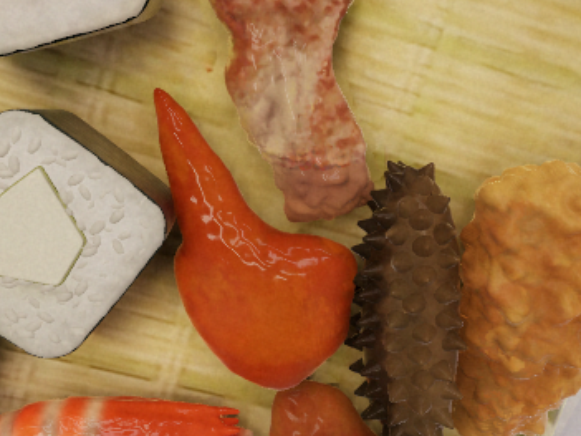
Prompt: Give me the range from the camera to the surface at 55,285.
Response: 11.0 centimetres

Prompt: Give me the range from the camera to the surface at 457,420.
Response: 13.6 centimetres

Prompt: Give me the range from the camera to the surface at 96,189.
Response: 10.8 centimetres

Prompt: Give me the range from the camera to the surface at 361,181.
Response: 12.3 centimetres

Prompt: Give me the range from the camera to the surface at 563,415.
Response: 16.8 centimetres

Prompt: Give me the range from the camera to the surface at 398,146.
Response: 13.5 centimetres

